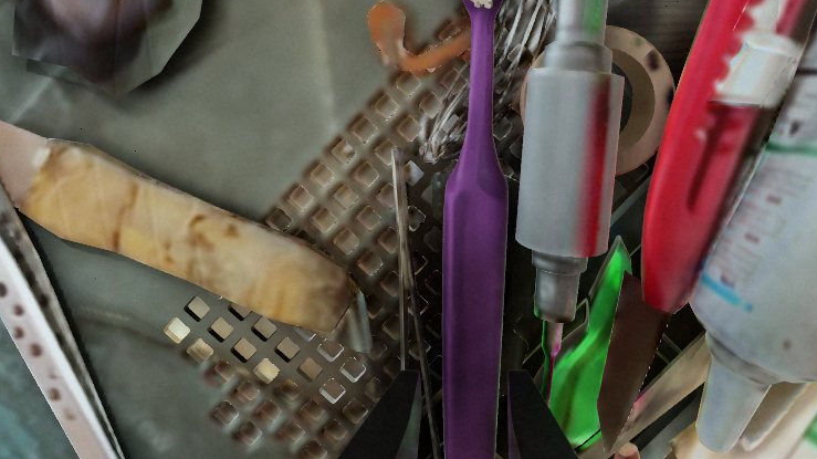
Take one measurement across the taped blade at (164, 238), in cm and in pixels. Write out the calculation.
True size ≈ 2.0 cm
Endpoints: (153, 267), (183, 191)
Size in pixels = sqrt((183 - 153)^2 + (267 - 191)^2) = 82 px
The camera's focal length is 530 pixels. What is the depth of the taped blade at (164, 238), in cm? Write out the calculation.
Depth = focal length * true size / size in pixels = 530 * 2.0 / 82 = 12.9 cm
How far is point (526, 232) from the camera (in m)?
0.098
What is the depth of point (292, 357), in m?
0.132
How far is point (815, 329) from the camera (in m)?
0.089
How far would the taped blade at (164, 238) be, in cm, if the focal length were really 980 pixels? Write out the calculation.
Depth = focal length * true size / size in pixels = 980 * 2.0 / 82 = 23.9 cm
